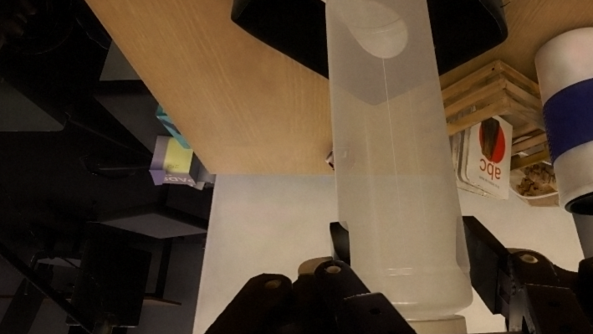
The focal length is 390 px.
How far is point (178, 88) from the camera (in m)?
0.472
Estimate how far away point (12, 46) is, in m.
0.486
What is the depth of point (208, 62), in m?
0.427
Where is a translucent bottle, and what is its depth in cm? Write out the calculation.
Position in the image: (390, 84)
Edge pixels: (333, 155), (448, 136)
Apparent span = sqrt((448 - 333)^2 + (155 - 136)^2) = 117 px
True span ≈ 4.8 cm
Distance = focal length * true span / apparent span = 390 * 4.8 / 117 = 16.0 cm
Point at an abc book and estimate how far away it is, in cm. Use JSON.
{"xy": [492, 146], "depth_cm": 48.2}
